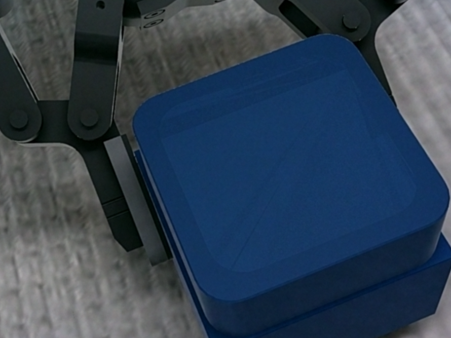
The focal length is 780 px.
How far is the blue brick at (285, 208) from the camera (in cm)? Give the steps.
Real size: about 6.4 cm
Opposite edges: (172, 255), (426, 152)
Size in the image = sqrt((426 - 172)^2 + (255 - 152)^2) = 274 px
Depth = focal length * real size / size in the image = 780 * 6.4 / 274 = 18.2 cm
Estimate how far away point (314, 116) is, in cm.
18.8
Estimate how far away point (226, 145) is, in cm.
18.6
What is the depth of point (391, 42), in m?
0.286
